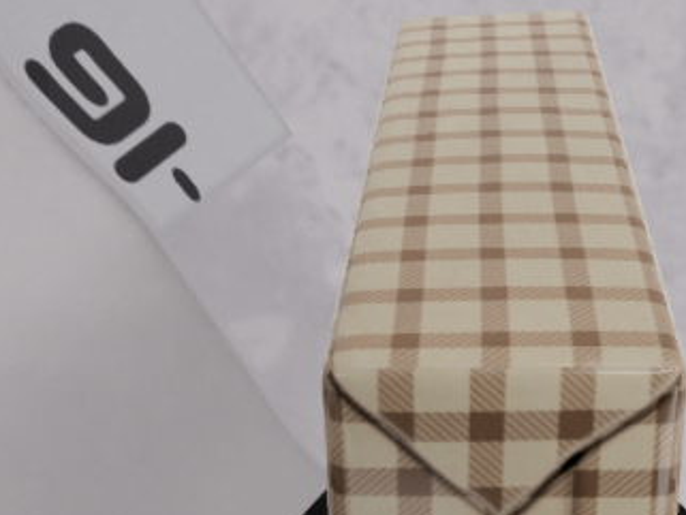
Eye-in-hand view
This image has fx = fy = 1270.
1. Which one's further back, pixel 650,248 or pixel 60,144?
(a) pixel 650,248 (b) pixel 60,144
b
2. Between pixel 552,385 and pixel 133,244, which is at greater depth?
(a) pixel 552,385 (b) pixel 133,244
b
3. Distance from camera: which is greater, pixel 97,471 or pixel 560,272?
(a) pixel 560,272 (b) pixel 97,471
b
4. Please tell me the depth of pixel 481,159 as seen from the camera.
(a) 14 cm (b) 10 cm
a
